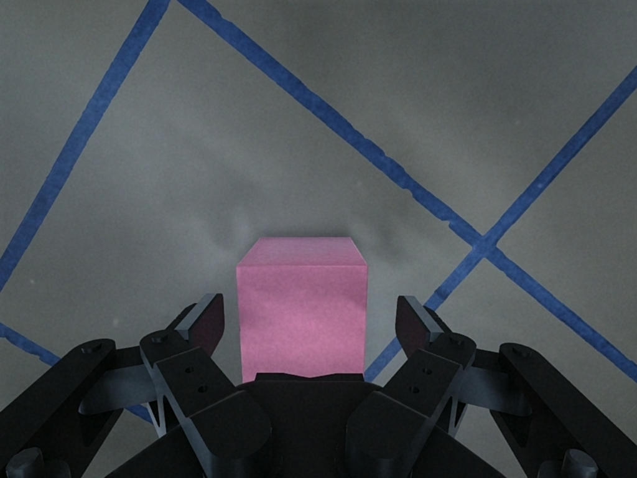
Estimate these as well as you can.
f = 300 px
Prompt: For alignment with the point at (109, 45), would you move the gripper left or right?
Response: It's left for the point at (109, 45).

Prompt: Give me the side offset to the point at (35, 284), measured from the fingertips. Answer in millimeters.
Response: Looks like 179 millimeters to the left.

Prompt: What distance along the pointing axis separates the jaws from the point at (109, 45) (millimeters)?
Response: Close to 44 millimeters.

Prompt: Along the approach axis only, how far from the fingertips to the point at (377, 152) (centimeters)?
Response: Approx. 4.4 centimeters.

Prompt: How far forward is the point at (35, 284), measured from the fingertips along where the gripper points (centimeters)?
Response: 4.3 centimeters more.

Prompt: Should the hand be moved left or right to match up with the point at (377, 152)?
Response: It's right for the point at (377, 152).

